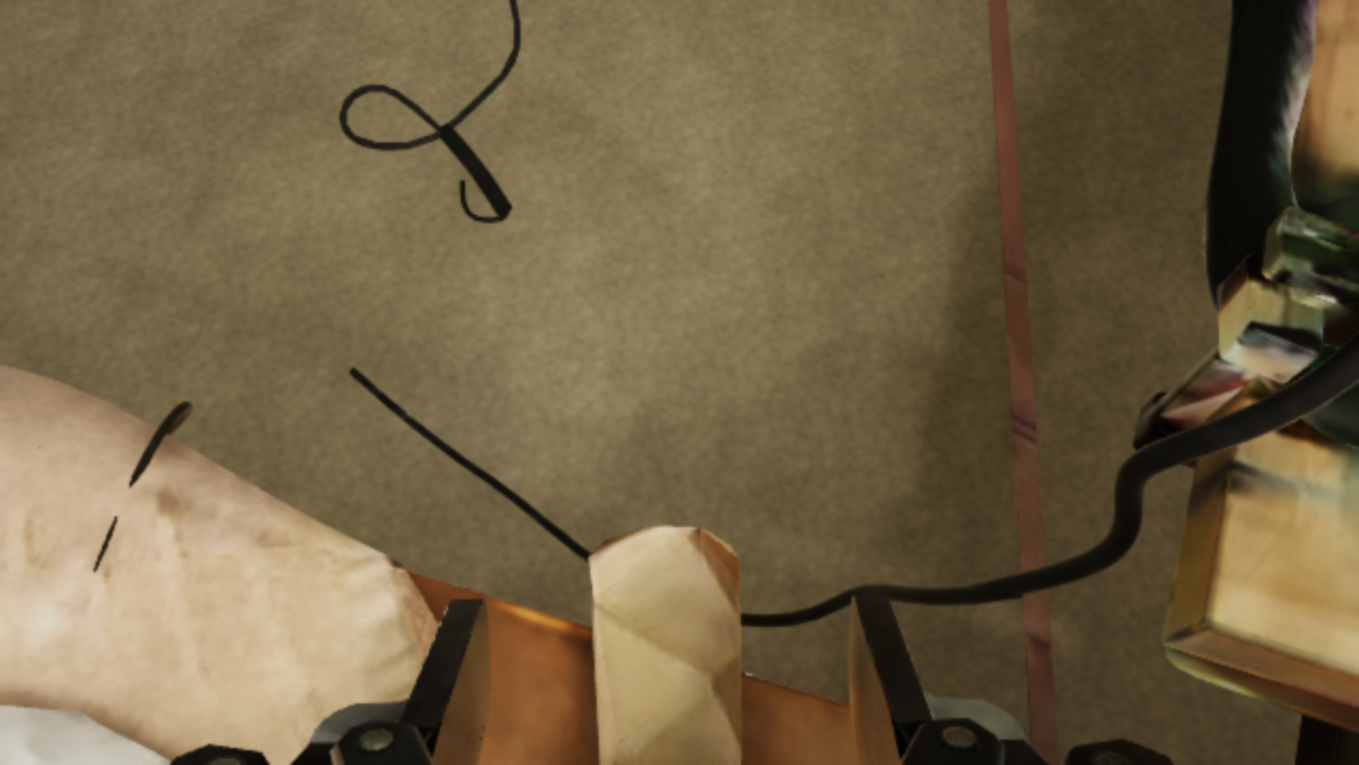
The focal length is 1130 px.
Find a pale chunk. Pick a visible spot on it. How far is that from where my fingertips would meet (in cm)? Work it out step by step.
Where the fingertips would meet: pixel (670, 632), depth ≈ 20.0 cm
Pale chunk: pixel (644, 712), depth ≈ 25.0 cm
Forward = object depth − fingertip depth = 25.0 − 20.0 = 5.0 cm
Right of the fingertips ≈ -0.6 cm
Down from the fingertips ≈ 2.9 cm
Total distance = √(forward² + right² + down²) = √(5.0² + (-0.6)² + 2.9²) = 5.8 cm
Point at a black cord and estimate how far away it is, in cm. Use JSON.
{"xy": [1253, 419], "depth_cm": 29.2}
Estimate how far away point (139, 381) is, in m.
1.16
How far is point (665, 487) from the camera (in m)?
1.11
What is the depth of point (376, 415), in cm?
114.5
